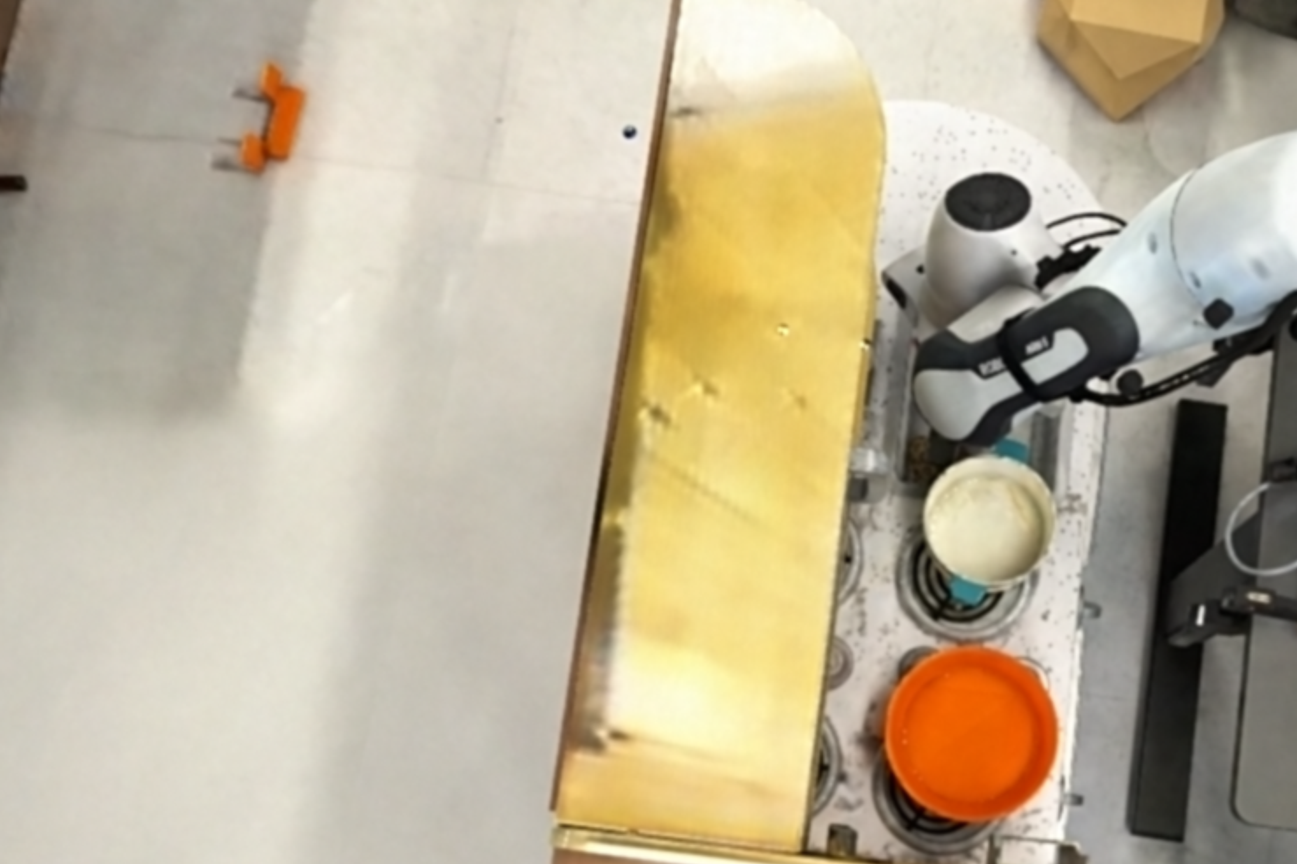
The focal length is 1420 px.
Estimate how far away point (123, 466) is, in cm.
197.7
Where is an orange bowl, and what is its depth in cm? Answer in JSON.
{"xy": [957, 729], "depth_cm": 134.1}
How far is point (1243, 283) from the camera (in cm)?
86.1
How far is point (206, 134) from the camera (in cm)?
205.8
